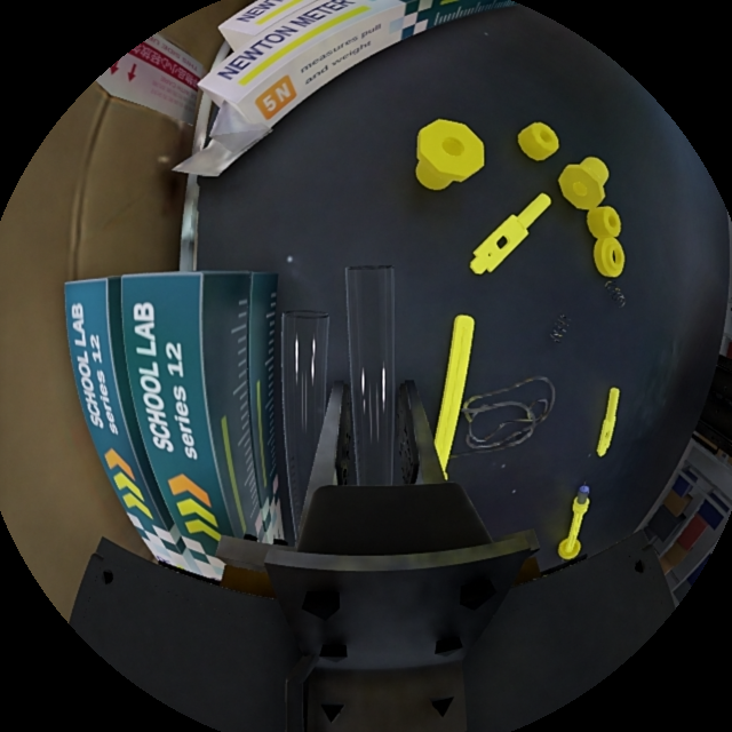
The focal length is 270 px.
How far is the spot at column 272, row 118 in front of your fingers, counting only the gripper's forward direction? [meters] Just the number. 0.032
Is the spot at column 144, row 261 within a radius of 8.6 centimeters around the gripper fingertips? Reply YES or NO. NO
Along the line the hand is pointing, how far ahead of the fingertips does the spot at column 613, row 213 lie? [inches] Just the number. 0.7
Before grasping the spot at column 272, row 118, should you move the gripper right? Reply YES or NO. NO
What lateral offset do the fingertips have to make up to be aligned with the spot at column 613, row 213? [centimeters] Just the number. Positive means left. -12.5
